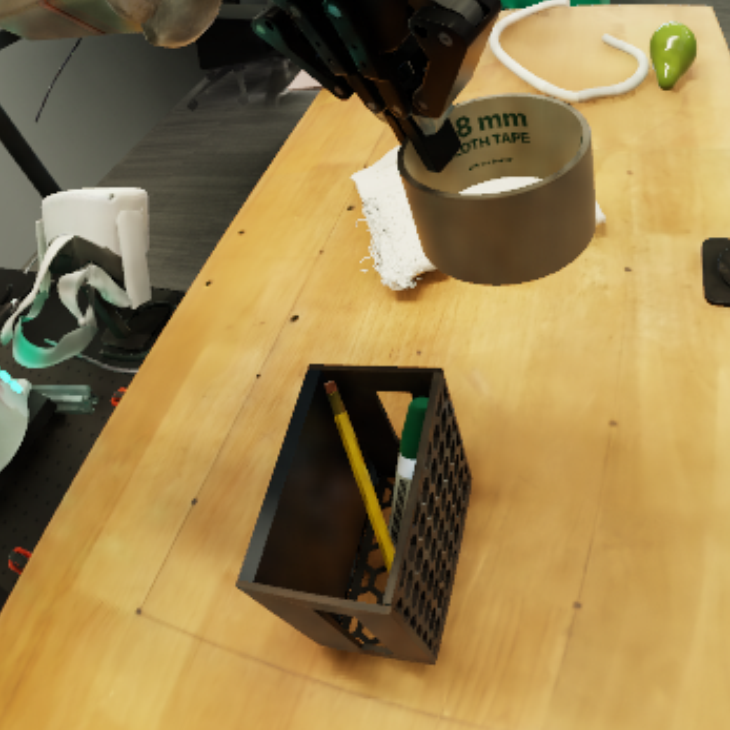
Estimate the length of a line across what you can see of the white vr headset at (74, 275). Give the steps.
True span: about 20.1 cm
Endpoints: (71, 191), (77, 355)
Span in the image = sqrt((77 - 71)^2 + (355 - 191)^2) = 164 px
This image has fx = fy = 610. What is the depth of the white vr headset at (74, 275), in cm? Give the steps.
Distance from the camera = focal length * true span / span in the image = 610 * 20.1 / 164 = 74.8 cm
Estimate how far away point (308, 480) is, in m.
0.332
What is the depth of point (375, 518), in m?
0.340
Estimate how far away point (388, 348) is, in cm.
51.5
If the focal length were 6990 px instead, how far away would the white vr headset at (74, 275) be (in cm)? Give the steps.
Distance from the camera = focal length * true span / span in the image = 6990 * 20.1 / 164 = 856.7 cm
